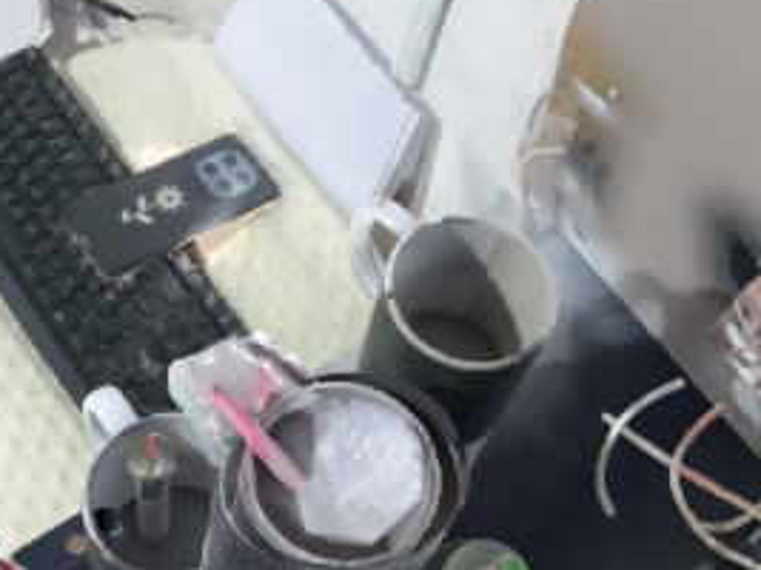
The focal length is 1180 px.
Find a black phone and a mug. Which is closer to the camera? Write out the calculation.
Black phone: at (155, 223), depth ≈ 94.6 cm
Mug: at (351, 446), depth ≈ 49.2 cm
Compare the depths: 49.2 < 94.6
Answer: mug
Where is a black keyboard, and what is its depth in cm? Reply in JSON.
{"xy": [24, 118], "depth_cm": 99.4}
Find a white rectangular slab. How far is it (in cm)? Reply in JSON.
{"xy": [357, 121], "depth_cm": 94.3}
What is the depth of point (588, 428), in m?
0.735
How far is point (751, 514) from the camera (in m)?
0.572
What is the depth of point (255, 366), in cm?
49.0
